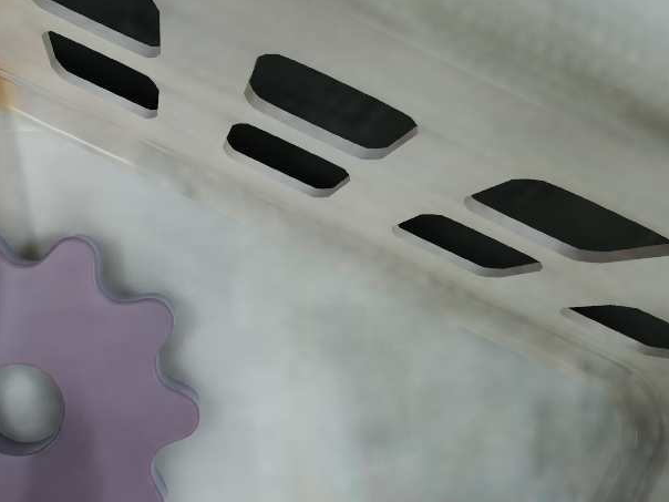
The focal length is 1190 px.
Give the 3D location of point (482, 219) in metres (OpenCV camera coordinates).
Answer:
(0.016, -0.003, 0.131)

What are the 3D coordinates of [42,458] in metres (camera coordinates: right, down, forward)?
(-0.042, 0.030, 0.170)

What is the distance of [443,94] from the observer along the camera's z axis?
8.9 centimetres

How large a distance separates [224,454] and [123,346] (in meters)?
0.025

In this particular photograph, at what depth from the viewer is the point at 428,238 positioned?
0.622ft

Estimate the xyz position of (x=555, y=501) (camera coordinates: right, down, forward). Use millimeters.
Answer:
(34, 38, 188)

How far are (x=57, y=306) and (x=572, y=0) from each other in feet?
0.370

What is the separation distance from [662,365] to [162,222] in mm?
75

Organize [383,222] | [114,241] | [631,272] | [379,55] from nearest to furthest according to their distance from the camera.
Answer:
[379,55], [631,272], [383,222], [114,241]

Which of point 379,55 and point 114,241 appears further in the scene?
point 114,241

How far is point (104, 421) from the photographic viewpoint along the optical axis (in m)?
0.171

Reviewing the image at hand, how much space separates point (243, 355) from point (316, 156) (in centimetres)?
3.3

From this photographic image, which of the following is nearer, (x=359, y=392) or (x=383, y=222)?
(x=383, y=222)

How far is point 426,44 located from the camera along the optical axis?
7.9 cm

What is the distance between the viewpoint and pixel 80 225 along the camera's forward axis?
17.8 cm

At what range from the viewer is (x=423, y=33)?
78 mm

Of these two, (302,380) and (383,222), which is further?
(302,380)

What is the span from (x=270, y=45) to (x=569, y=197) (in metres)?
0.103

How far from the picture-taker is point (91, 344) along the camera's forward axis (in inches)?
6.68

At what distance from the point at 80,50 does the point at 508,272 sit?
0.246 feet

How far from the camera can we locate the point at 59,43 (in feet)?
0.597

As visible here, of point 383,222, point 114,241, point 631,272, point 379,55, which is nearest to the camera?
point 379,55

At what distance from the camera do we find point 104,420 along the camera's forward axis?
0.171m
